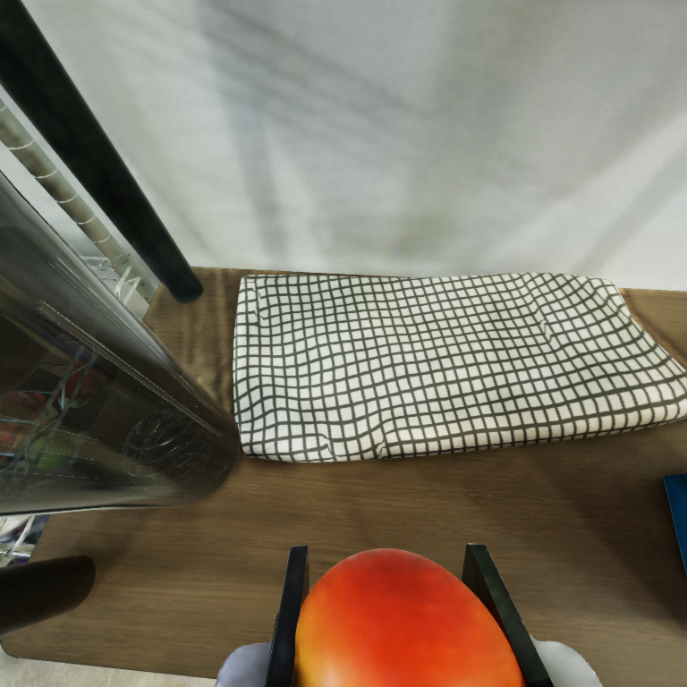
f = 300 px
### I need to know: is the white patterned cloth seen at <367, 355> over 150 mm from the camera? (Y/N)
Y

### Depth-wise, which is further back, point <492, 351> or point <539, 490>?
point <492, 351>

### Which sits closer to the camera, point <556, 455> or point <489, 140>, in this frame?
point <556, 455>

### Ranking point <465, 466> and point <428, 130> by distance from the camera, which comes out farther?
point <428, 130>

